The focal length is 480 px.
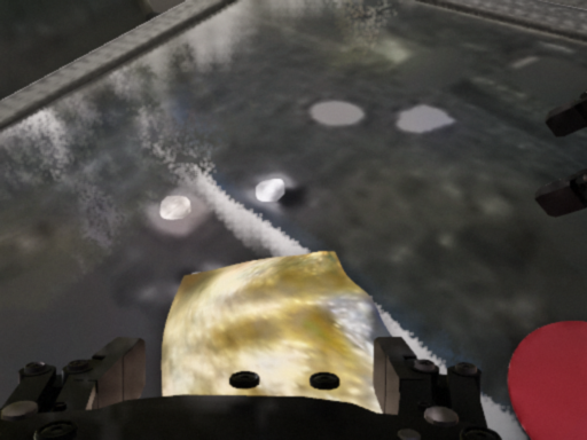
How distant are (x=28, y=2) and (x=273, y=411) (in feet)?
2.664

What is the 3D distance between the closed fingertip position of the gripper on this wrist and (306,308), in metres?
0.152

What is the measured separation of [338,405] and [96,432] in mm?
43

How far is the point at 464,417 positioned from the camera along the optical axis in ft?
0.311

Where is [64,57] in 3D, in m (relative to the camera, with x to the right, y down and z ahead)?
(-0.358, -0.254, 0.754)

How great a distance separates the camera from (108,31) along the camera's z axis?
0.775m

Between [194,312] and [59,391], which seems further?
[194,312]

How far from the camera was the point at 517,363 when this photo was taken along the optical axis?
26.9 centimetres

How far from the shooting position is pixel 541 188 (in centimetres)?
26.4

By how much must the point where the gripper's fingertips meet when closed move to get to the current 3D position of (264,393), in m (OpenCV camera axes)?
(-0.005, 0.052, 0.116)

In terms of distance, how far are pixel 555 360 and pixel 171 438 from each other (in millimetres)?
254

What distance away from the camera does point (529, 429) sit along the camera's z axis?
0.246m

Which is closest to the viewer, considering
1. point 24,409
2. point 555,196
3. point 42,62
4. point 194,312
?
point 24,409

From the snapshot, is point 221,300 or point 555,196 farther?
point 221,300

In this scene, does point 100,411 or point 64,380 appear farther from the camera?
point 64,380

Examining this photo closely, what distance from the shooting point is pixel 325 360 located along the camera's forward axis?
0.270 meters

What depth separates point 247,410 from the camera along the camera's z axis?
0.090 meters

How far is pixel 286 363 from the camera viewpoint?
0.273 m

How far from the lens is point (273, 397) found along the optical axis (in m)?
0.096

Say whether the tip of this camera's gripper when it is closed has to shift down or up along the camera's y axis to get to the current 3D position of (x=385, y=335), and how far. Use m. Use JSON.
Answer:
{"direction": "down", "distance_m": 0.025}

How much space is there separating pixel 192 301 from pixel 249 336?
4.8cm

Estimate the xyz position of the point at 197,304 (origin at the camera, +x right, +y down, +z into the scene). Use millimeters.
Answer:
(-61, 54, 309)

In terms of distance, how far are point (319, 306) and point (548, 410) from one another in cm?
13.5

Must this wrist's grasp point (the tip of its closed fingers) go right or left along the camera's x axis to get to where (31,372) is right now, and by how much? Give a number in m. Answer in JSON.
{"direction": "left", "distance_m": 0.052}

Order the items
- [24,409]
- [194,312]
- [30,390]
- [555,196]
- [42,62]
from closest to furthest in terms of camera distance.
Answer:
[24,409] → [30,390] → [555,196] → [194,312] → [42,62]

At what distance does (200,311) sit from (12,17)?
0.637 meters

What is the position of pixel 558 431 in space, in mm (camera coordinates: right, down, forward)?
(134, 107, 244)
